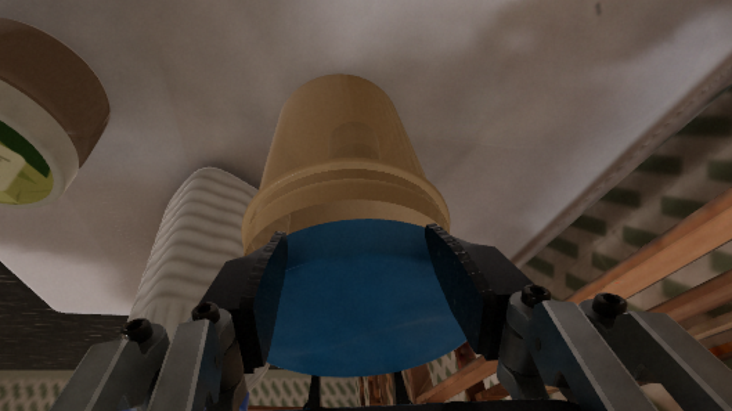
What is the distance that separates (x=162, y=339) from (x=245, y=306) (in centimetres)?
1.8

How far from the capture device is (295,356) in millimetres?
186

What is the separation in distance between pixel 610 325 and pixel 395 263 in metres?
0.077

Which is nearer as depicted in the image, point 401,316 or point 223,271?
point 223,271

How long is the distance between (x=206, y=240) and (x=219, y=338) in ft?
0.705

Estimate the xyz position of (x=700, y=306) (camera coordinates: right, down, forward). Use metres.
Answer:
(0.273, 0.087, 0.290)

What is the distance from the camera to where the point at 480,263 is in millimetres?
94

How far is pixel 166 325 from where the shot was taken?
20.2cm

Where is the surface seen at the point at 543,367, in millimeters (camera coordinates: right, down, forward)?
(31, 30, 60)

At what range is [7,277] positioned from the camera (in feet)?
3.637

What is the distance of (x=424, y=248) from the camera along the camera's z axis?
13.8 cm

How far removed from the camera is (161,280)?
0.228 m

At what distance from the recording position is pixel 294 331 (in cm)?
16.7

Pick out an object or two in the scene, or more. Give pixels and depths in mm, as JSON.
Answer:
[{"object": "wooden shelf rack", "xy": [717, 222], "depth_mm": 204}, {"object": "small brown jar", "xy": [76, 86], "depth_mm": 222}]

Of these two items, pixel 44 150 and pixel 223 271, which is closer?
pixel 223 271

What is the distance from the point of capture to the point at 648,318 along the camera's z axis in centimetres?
5.7

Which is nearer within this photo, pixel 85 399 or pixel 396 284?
pixel 85 399

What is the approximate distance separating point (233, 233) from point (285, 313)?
0.147 m
